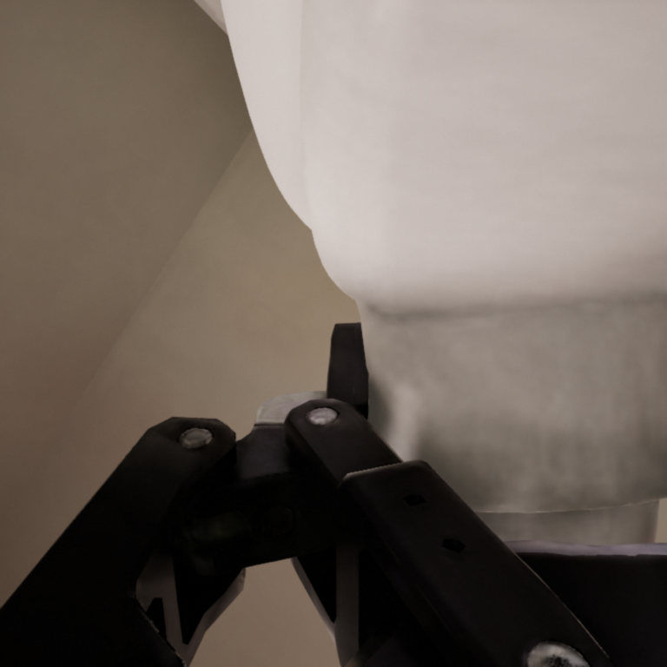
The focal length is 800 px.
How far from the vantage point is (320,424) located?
11.8 cm

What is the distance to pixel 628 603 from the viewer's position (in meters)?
0.09

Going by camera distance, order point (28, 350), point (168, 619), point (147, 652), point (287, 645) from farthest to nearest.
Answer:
point (28, 350), point (287, 645), point (168, 619), point (147, 652)

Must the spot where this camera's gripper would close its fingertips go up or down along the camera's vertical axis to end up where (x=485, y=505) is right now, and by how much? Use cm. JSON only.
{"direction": "down", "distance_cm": 2.0}

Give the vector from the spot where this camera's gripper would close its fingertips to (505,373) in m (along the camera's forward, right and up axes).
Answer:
(-0.054, -0.009, -0.001)

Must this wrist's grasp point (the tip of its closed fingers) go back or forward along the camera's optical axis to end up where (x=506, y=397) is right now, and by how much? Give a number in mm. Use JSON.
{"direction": "back", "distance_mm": 54}

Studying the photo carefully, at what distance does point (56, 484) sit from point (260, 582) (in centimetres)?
43.1

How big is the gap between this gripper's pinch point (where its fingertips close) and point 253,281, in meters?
1.06

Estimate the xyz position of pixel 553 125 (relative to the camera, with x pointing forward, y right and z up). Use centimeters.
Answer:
(7.4, 2.0, 1.9)

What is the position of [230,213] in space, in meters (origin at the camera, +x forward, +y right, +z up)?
(1.284, -0.166, 0.194)

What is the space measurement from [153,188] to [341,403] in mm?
1172

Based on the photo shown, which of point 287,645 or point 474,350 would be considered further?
point 287,645

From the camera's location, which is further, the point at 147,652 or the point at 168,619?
the point at 168,619

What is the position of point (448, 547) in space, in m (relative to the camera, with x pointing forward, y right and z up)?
(0.087, 0.013, -0.023)

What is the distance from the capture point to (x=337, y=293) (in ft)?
3.72

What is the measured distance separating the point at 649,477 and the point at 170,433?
7.0 cm

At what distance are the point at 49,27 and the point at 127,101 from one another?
0.494ft

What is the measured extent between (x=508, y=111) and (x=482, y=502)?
62 mm

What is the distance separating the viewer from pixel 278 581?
1.04 meters

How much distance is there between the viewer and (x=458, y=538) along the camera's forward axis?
0.09 m

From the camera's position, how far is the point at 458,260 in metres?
0.10

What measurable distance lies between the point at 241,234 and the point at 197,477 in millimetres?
1173

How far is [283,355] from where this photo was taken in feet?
3.77

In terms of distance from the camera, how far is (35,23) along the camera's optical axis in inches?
39.45

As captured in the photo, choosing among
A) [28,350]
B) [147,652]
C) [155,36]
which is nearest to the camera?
[147,652]

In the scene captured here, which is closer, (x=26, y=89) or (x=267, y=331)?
(x=26, y=89)

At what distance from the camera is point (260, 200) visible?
1.26 m
